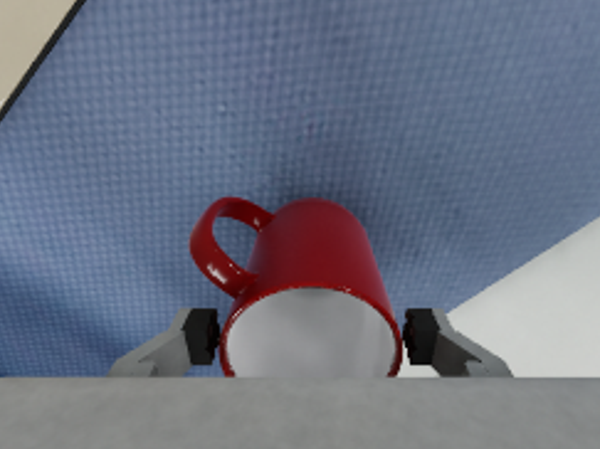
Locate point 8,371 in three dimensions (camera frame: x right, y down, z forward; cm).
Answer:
(-21.0, 11.0, 27.3)

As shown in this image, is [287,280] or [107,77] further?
[107,77]

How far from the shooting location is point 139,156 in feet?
0.68

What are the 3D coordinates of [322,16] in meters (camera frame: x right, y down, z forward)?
(0.011, -0.089, 0.179)

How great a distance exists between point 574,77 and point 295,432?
7.93 inches

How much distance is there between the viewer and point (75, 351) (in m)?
0.26

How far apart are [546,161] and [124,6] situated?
0.705 feet

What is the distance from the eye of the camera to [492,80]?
0.18 metres

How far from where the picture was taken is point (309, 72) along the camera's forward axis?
0.19 metres

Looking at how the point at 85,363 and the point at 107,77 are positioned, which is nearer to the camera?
the point at 107,77

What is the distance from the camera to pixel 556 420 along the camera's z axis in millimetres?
87

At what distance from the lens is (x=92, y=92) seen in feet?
0.64

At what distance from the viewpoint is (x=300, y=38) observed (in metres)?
0.18

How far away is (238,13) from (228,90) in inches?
1.23

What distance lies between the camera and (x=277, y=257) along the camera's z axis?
145 millimetres

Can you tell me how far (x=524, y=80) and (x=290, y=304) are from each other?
0.535 ft
